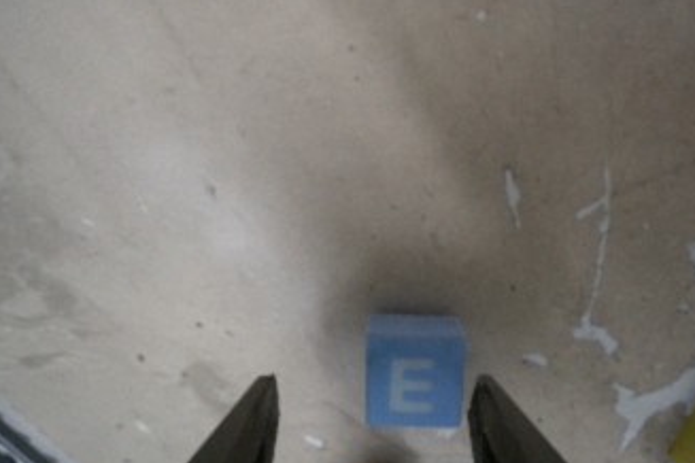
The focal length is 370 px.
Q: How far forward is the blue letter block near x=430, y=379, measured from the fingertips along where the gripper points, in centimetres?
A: Roughly 0.8 centimetres ahead of the tips.
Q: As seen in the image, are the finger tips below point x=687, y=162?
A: Yep.
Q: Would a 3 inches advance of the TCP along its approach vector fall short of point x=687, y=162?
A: Nope.
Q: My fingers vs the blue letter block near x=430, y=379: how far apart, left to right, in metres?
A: Close to 0.016 metres to the right.
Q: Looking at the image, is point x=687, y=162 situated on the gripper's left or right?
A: The answer is right.
